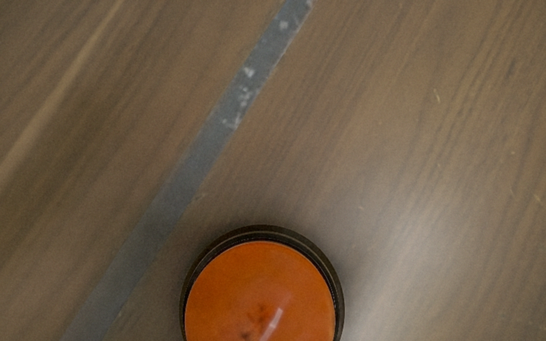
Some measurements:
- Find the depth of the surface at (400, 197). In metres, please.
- 0.214 metres.
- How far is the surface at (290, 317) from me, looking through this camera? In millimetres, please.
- 164 millimetres.
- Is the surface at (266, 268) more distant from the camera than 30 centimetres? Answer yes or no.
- No.
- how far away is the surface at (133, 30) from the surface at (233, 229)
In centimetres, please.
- 14.0 centimetres.
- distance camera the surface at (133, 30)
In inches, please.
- 9.1 inches.
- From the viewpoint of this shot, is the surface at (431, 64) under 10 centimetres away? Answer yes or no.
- No.
